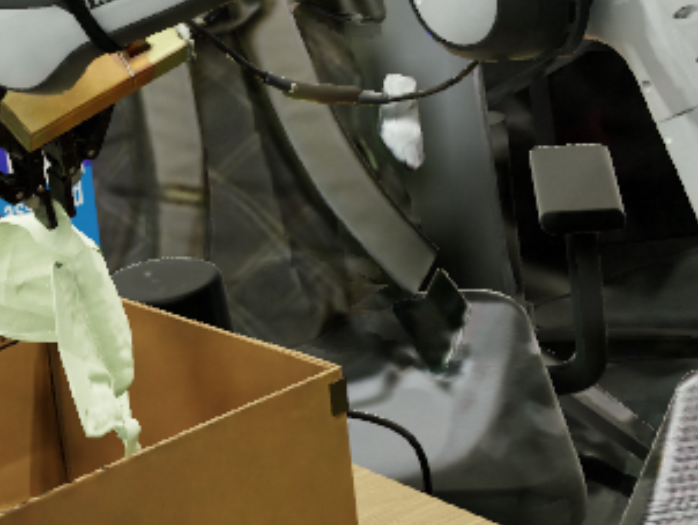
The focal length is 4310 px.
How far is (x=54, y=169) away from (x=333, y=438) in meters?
0.280

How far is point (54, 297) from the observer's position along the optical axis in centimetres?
306.2

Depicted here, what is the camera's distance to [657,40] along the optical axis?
250.1cm

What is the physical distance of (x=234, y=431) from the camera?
3.040 metres

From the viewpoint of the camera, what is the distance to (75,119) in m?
2.904

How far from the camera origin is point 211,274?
11.839 feet

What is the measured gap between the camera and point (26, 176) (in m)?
3.043

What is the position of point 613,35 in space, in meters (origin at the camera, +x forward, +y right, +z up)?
(2.530, 0.155, 0.133)

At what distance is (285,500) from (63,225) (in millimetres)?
253

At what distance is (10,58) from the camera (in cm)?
277.5

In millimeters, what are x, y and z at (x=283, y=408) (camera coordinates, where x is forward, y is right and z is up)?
(3067, -47, -104)

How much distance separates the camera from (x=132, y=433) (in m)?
3.102

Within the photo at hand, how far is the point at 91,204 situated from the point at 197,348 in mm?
575

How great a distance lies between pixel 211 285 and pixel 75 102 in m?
0.707

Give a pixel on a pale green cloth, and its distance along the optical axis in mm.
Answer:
(61, 283), 3080 mm
